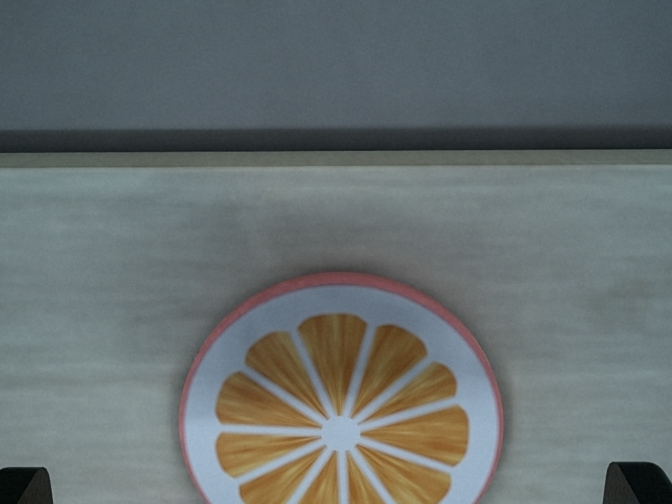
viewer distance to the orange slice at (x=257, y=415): 14.5 centimeters
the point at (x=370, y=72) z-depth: 15.0 centimeters
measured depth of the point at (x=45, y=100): 15.2 centimeters
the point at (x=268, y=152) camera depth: 15.1 centimeters
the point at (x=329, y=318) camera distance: 13.9 centimeters
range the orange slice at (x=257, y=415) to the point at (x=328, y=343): 1.9 centimeters
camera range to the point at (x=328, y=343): 14.0 centimeters
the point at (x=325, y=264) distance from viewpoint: 14.1 centimeters
